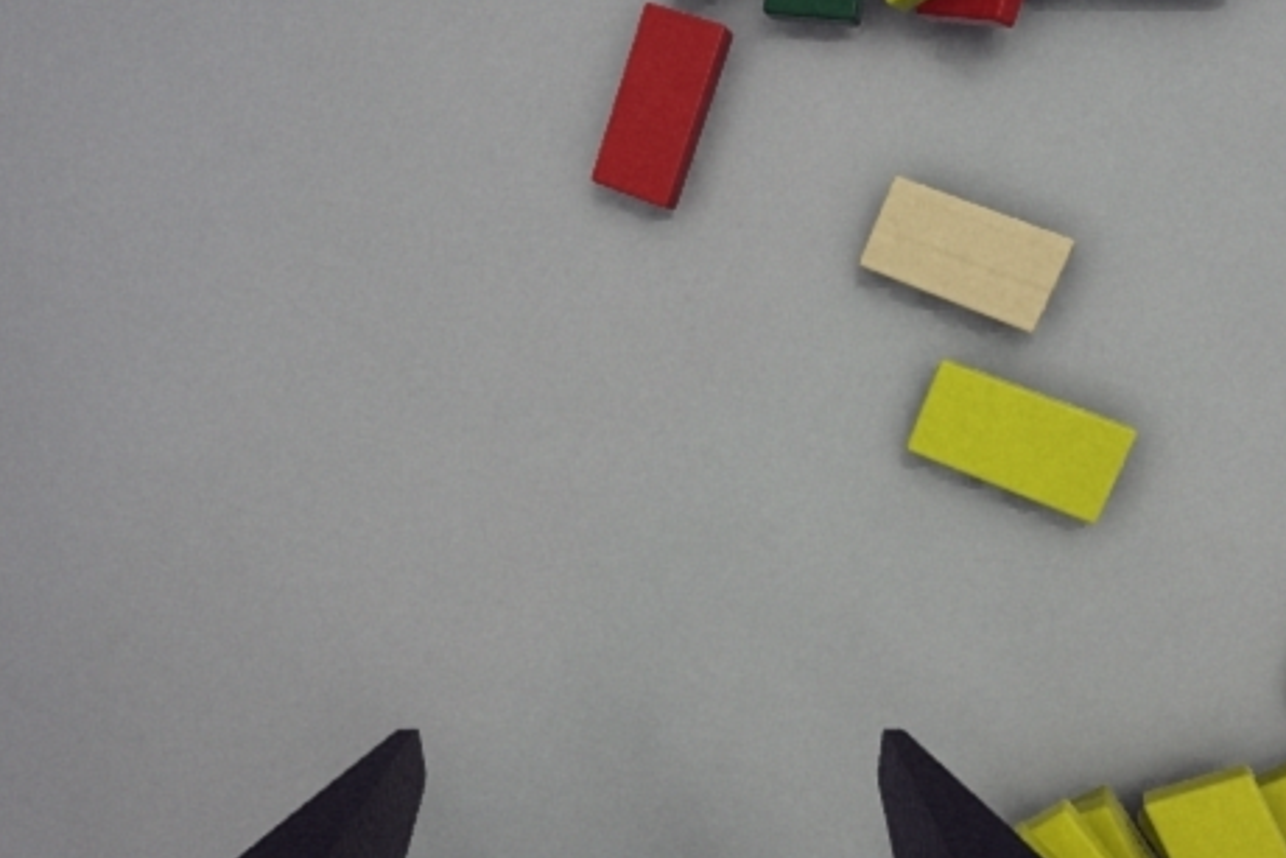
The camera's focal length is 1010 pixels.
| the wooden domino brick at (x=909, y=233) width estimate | 2.1 cm |
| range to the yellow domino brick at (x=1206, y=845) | 20.3 cm |
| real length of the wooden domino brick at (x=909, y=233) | 4.0 cm |
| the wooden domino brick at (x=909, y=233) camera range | 21.7 cm |
